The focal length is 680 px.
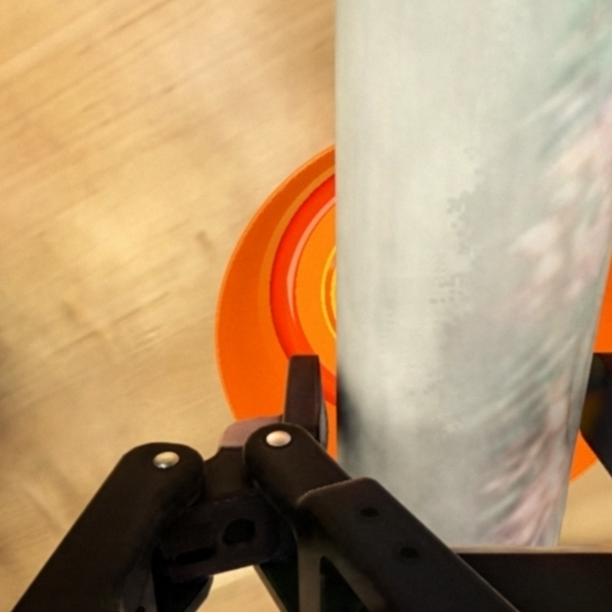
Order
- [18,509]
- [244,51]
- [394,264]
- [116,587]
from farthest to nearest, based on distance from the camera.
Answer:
1. [18,509]
2. [244,51]
3. [394,264]
4. [116,587]

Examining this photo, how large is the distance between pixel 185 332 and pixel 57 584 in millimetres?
155

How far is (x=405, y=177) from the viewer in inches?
4.72

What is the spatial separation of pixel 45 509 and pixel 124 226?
120 mm

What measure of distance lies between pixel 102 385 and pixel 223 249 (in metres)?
0.07

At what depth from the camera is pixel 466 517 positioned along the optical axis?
0.443 feet

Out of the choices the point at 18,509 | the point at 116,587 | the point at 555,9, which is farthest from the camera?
the point at 18,509

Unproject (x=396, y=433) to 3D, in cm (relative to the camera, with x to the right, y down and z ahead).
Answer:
(1.8, 2.6, 13.5)

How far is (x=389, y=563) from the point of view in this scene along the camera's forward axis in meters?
0.08

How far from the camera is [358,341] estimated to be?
0.14 m

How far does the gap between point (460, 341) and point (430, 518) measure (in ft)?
0.13

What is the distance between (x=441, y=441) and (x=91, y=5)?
0.16 meters

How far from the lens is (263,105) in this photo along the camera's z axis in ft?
0.69

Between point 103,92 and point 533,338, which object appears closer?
point 533,338

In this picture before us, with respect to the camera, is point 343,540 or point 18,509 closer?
point 343,540

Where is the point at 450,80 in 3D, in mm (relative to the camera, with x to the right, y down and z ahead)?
(23, -36, 111)

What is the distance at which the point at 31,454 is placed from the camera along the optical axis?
0.829 feet

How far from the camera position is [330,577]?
92 mm

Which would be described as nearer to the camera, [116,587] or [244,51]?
[116,587]

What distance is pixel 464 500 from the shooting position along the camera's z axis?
134 millimetres

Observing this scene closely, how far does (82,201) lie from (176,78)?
50 mm

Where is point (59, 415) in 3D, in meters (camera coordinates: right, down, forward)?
(-0.091, 0.040, 0.247)

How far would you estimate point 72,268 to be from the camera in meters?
0.23
